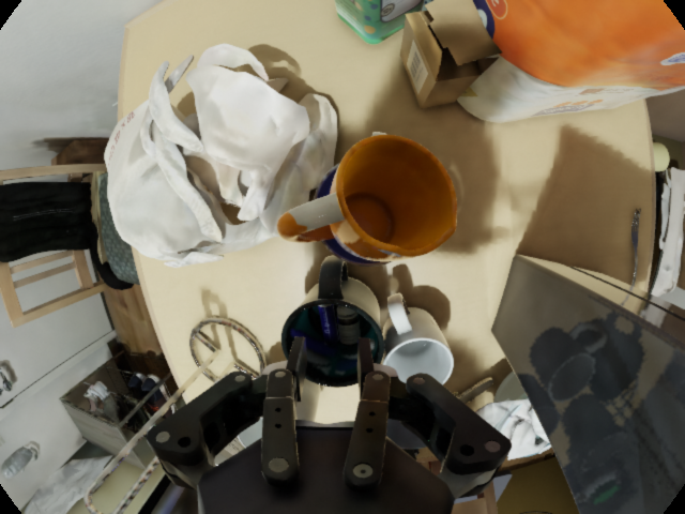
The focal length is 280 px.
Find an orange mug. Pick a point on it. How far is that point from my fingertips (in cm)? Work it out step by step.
Where the fingertips would meet: pixel (332, 350), depth: about 17.1 cm
Orange mug: pixel (374, 218), depth: about 25.9 cm
Ahead = object depth - fingertip depth = 25.9 - 17.1 = 8.8 cm
Right of the fingertips: about 3.6 cm
Down from the fingertips: about -9.4 cm
Total distance = sqrt(ahead^2 + right^2 + down^2) = sqrt(8.8^2 + 3.6^2 + (-9.4)^2) = 13.4 cm
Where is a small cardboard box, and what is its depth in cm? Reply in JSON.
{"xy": [443, 65], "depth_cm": 18.9}
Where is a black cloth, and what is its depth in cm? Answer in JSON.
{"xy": [45, 229], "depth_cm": 51.8}
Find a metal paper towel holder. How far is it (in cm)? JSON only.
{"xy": [192, 347], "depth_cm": 39.2}
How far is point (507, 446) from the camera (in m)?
0.07
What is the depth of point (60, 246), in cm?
58.1
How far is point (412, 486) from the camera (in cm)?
6.6
